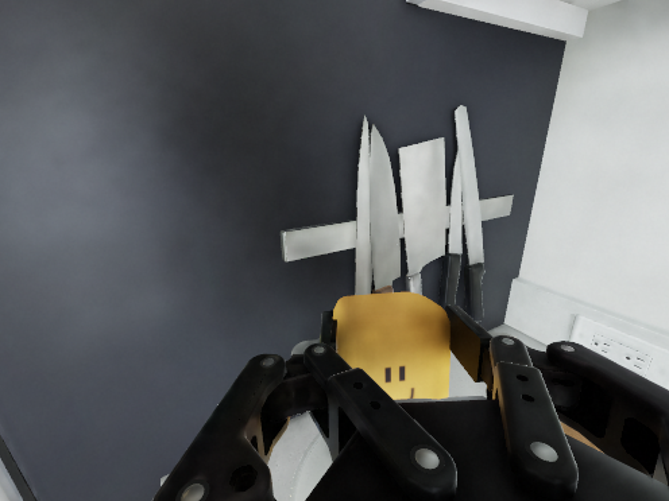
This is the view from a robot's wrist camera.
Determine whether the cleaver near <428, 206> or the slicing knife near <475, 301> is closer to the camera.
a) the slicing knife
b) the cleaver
b)

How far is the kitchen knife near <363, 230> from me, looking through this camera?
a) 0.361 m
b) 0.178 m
a)

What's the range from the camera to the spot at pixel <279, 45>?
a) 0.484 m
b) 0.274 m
b)

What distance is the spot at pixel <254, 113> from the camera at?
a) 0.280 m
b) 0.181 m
a)

